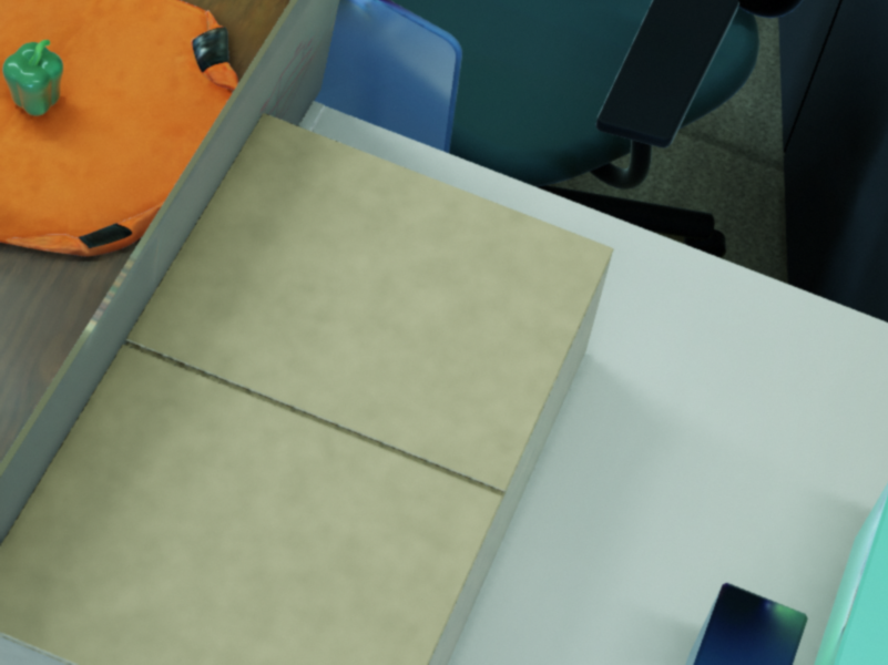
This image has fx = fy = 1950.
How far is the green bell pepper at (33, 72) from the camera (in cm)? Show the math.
Actual span ≈ 6.1 cm
Endpoints: (23, 44), (48, 110)
Apparent span = sqrt((48 - 23)^2 + (110 - 44)^2) = 71 px
Depth = focal length * actual span / apparent span = 1950 * 6.1 / 71 = 167.5 cm
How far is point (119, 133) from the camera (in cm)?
169.8
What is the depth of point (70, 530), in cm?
144.0
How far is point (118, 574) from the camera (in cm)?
142.6
